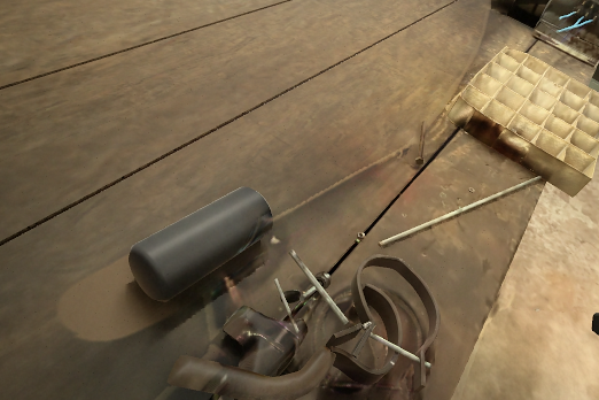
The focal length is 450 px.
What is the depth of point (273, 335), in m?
0.35
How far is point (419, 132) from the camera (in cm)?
65.4
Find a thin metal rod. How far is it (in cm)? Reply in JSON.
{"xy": [335, 310], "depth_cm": 35.2}
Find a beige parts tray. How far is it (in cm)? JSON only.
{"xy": [545, 147], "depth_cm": 69.8}
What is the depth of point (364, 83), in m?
0.71
